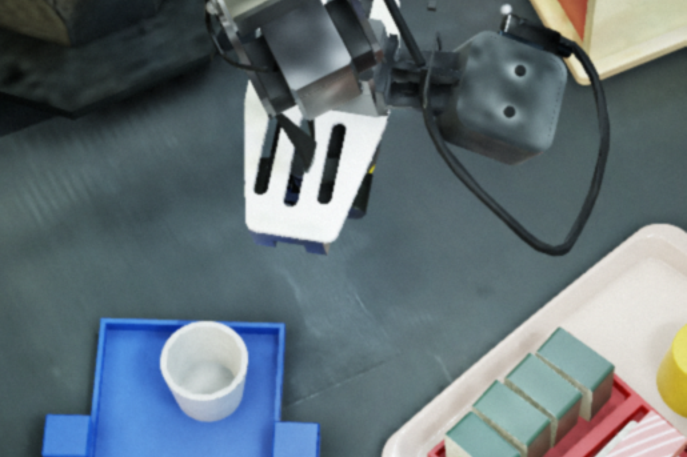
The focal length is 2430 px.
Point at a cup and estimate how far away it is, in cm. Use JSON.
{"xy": [215, 383], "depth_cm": 129.9}
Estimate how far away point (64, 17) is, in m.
1.351
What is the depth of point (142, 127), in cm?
138.8
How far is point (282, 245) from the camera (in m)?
1.346
